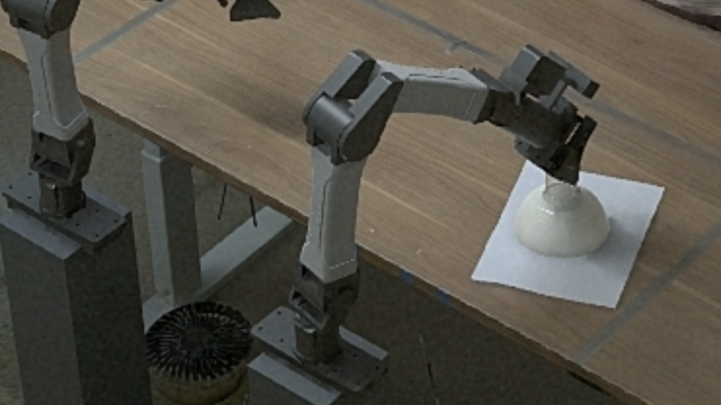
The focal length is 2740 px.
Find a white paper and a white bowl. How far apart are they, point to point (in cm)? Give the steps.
White paper: pixel (599, 283), depth ≈ 392.2 cm
White bowl: pixel (542, 213), depth ≈ 396.5 cm
Difference across the image ≈ 12.6 cm
Depth difference = 396.5 - 392.2 = 4.3 cm
Total distance = sqrt(difference across the image^2 + depth difference^2) = sqrt(12.6^2 + 4.3^2) = 13.3 cm
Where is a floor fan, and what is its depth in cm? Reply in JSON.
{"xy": [180, 353], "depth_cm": 495.7}
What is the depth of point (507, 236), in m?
4.007
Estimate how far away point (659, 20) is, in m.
4.436
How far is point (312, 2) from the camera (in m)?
4.484
